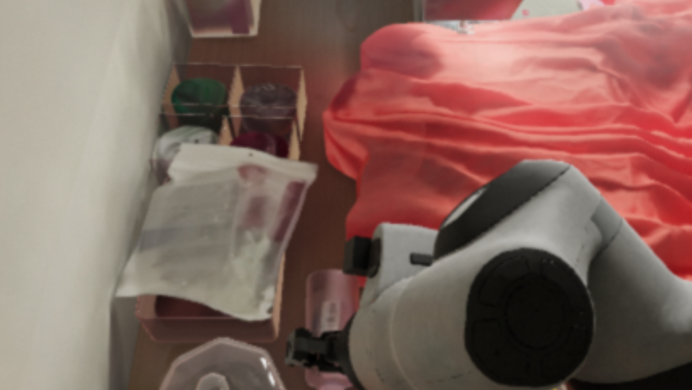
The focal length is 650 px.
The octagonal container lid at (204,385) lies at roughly 56.4 centimetres from the camera.
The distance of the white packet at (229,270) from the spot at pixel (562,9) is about 53.1 centimetres.
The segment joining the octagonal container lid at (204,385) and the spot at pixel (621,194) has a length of 43.8 centimetres.
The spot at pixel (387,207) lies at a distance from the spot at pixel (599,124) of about 25.3 centimetres.
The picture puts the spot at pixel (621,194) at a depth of 65.7 centimetres.
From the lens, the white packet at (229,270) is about 62.9 centimetres away.
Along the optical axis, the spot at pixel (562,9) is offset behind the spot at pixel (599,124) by 11.6 centimetres.
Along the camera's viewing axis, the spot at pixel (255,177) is 68.6 centimetres out.
